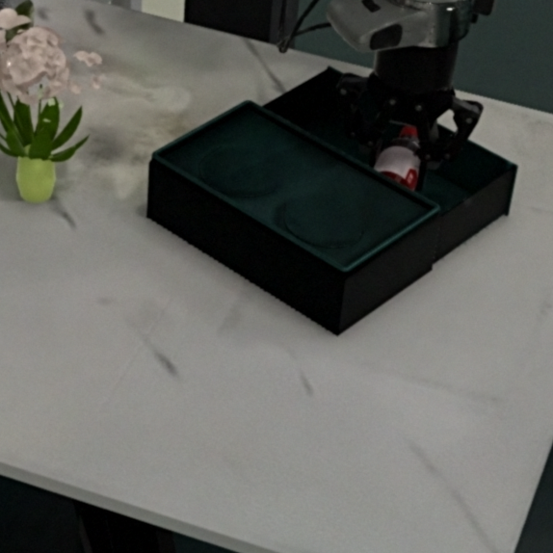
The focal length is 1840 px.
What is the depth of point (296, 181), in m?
1.723
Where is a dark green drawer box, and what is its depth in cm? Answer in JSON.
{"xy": [298, 226], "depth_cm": 166.9}
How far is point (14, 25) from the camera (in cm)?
173.8
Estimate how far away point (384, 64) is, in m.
1.691
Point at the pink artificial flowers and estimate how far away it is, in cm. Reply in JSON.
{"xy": [28, 64], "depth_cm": 168.3}
